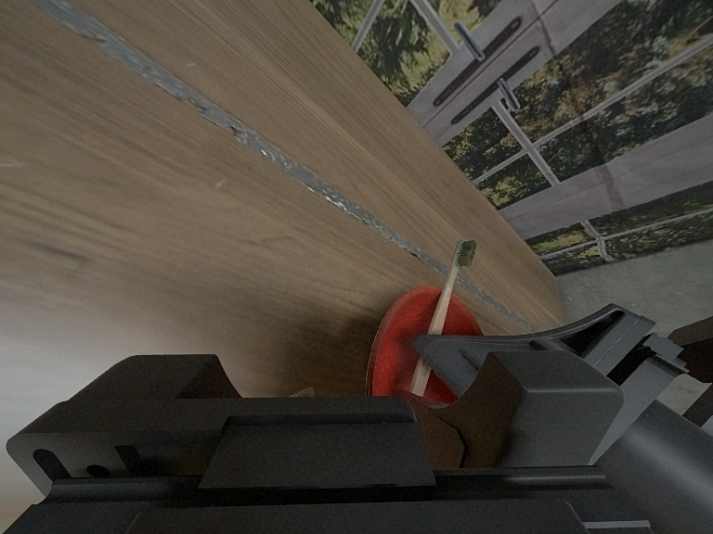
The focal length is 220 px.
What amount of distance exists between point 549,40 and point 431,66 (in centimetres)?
14.3

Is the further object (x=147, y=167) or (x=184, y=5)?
(x=184, y=5)

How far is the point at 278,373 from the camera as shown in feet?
0.51

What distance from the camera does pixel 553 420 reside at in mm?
42

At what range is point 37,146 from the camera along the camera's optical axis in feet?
0.38

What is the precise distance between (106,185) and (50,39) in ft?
0.30

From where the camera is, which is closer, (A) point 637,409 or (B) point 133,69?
(A) point 637,409

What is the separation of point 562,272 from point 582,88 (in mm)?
564

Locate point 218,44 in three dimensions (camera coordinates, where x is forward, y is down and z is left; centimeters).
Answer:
(19.4, -19.5, 12.1)

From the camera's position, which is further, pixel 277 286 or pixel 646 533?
pixel 277 286

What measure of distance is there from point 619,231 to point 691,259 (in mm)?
151

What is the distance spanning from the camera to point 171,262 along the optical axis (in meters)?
0.14

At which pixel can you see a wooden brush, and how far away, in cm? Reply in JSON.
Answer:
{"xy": [464, 260], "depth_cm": 20.2}

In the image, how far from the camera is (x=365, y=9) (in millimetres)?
296

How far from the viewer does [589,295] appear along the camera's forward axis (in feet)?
2.03

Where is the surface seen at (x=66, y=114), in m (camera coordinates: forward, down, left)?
(0.124, -0.086, 0.163)

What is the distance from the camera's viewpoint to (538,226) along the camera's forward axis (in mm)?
563

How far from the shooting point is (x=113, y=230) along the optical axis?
0.404 ft
